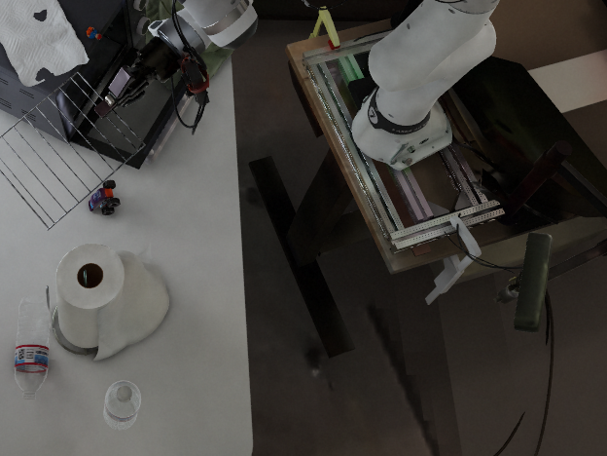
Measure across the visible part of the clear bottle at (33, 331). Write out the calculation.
Real size ≈ 19.5 cm
Opposite edges: (28, 399), (36, 295)
Size in the image = sqrt((36 - 28)^2 + (399 - 295)^2) = 104 px
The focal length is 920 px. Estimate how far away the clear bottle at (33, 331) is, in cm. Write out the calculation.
Depth = focal length * real size / size in the image = 920 * 19.5 / 104 = 172.5 cm
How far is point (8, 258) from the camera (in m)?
1.869
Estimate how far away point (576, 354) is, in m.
2.678
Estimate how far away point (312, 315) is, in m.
2.540
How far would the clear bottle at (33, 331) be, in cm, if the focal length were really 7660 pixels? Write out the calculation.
Depth = focal length * real size / size in the image = 7660 * 19.5 / 104 = 1436.2 cm
